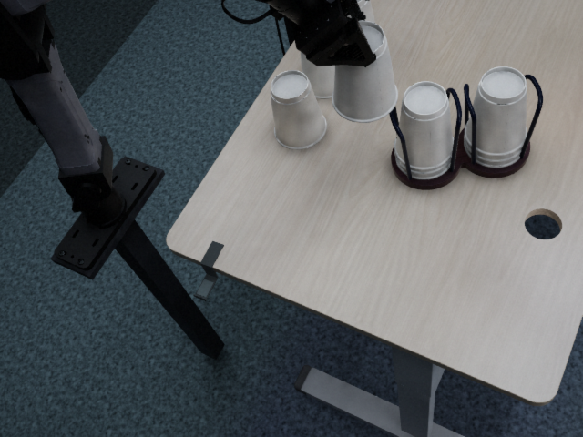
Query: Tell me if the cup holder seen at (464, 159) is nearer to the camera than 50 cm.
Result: no
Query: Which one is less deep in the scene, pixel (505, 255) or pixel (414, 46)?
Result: Looks like pixel (505, 255).
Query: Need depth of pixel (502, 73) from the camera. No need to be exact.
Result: Depth: 90 cm.
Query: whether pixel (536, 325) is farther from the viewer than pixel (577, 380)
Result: no
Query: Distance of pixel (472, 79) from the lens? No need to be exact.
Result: Looks like 109 cm.
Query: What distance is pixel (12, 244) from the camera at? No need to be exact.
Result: Its depth is about 187 cm.
